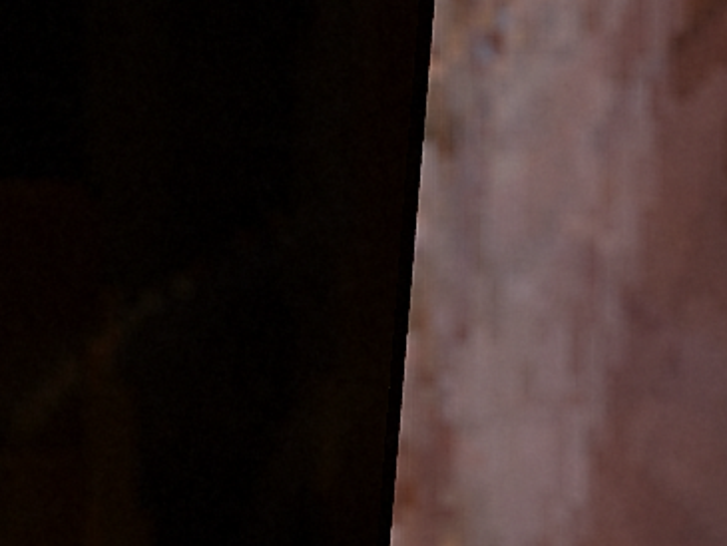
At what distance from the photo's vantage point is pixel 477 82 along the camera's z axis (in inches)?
24.70

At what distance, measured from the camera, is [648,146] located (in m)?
0.441

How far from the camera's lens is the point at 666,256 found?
0.429m

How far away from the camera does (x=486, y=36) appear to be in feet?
2.001

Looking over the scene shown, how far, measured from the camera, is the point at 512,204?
1.901 ft

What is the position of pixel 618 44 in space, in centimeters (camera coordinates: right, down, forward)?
(11.2, -10.2, 46.3)

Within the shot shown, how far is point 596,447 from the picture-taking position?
0.490 m

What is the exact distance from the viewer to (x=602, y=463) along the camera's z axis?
0.484 m

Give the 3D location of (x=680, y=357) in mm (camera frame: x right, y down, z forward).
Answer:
(130, 37, 420)

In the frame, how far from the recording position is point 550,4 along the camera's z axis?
527 mm

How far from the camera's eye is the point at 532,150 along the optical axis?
552 millimetres

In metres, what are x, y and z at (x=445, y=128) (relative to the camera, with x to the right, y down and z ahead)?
(0.054, -0.099, 0.686)
